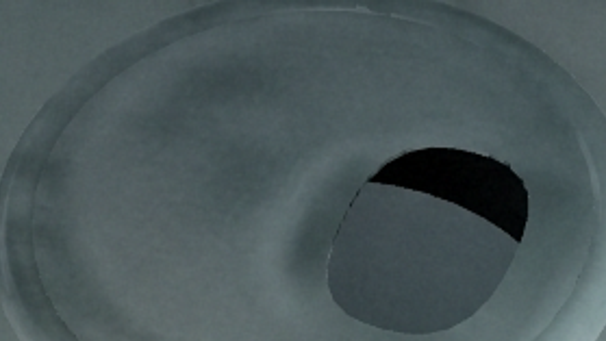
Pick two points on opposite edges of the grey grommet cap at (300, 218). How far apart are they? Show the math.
True span ≈ 6.0 cm
Endpoints: (32, 218), (592, 218)
Span in pixels = 592 − 32 = 560 px
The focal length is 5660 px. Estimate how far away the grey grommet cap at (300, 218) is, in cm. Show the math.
Distance = focal length × true span / span in pixels = 5660 × 6.0 / 560 = 60.6 cm
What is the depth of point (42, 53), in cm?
62.7
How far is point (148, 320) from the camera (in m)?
0.598
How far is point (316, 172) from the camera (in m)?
0.611
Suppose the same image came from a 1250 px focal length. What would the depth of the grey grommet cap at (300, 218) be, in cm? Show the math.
Distance = focal length × true span / span in pixels = 1250 × 6.0 / 560 = 13.4 cm
